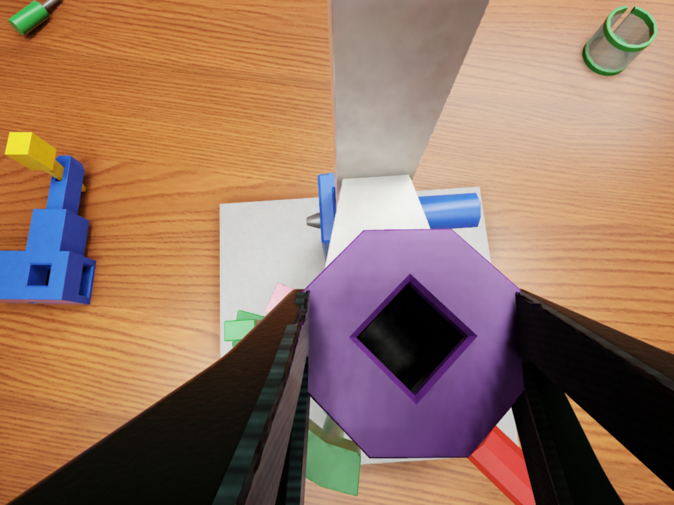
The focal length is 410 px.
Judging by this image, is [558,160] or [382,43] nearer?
[382,43]

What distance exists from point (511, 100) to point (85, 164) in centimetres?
35.7

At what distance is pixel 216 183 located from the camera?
334 mm

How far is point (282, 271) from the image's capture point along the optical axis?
0.998 feet

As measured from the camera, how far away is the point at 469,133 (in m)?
0.341

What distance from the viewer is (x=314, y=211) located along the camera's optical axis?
31.4 cm

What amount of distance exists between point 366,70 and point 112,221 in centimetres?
31.2

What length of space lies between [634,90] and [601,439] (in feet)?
0.923

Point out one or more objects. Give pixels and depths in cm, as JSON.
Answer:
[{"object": "yellow block", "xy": [24, 144], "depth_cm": 26.6}, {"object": "transparent cylinder", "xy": [607, 52], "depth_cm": 33.1}]

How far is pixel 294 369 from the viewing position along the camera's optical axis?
51 mm

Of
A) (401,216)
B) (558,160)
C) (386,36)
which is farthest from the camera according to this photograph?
(558,160)

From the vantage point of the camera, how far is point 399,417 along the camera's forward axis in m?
0.074

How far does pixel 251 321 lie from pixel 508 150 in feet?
0.934

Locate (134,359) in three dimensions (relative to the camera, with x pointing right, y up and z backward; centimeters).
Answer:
(-14.9, -7.9, -30.4)

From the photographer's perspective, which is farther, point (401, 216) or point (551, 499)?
point (401, 216)

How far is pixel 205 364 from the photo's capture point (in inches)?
11.90

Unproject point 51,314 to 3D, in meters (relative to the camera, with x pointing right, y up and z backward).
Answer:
(-0.216, -0.047, -0.312)

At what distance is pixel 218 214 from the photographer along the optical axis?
0.328 meters
